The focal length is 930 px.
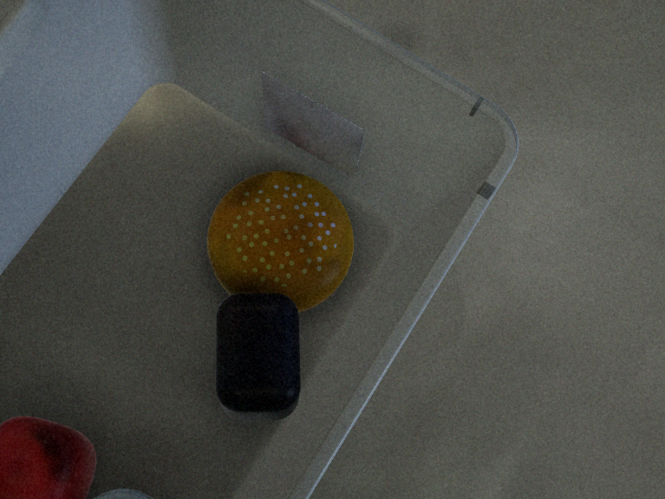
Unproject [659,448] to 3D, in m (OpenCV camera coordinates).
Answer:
(0.157, 0.095, 0.447)

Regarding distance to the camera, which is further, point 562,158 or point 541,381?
point 562,158

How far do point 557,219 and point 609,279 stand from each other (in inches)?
1.56

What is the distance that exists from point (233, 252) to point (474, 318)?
12.3 cm

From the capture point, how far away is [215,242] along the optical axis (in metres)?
0.434

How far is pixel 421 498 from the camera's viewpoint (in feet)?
1.407

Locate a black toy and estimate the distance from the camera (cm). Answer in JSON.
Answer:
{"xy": [242, 370], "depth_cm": 38.5}

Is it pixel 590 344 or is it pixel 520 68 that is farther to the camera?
pixel 520 68

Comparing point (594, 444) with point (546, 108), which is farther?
point (546, 108)

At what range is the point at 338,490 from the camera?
42.6 centimetres

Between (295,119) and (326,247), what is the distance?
0.206ft

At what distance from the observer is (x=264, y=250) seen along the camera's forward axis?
428 mm

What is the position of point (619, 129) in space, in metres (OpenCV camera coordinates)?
(0.152, -0.063, 0.495)

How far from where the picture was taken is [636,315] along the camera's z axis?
0.465 metres

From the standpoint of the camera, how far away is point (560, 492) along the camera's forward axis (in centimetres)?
43.6

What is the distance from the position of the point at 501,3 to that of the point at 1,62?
281 mm

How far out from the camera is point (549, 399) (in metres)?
0.448

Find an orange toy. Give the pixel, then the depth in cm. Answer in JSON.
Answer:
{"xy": [277, 236], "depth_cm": 42.9}

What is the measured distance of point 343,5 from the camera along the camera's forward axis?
1.640 feet
